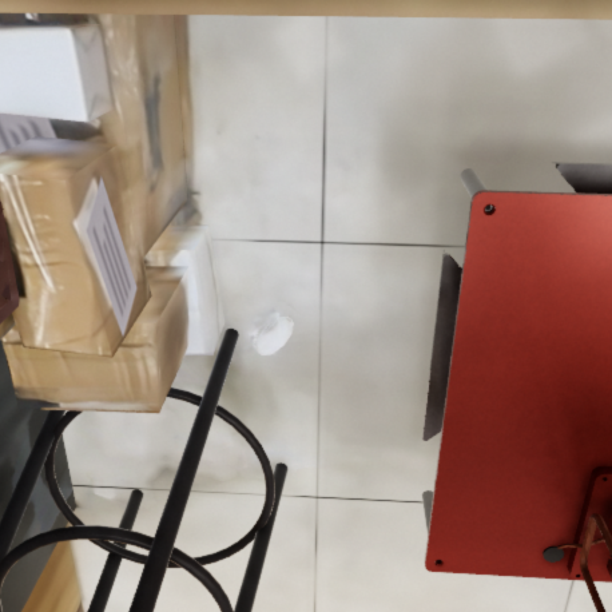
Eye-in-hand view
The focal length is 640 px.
- Say the depth of the small white parcel at pixel x=14, y=64. Give it in mm. Digits only.
= 584
- Length of the straight line joining the small white parcel at pixel x=14, y=64 and the spot at x=499, y=362, in mm? Digits only.
= 606
- Please estimate how far the black metal stool at pixel x=165, y=540 lies from the spot at x=142, y=409. Give it in mm. Digits only.
= 164
- Less than 1300 mm between the lens and the black metal stool at pixel x=165, y=540? Reply YES or NO.
= YES
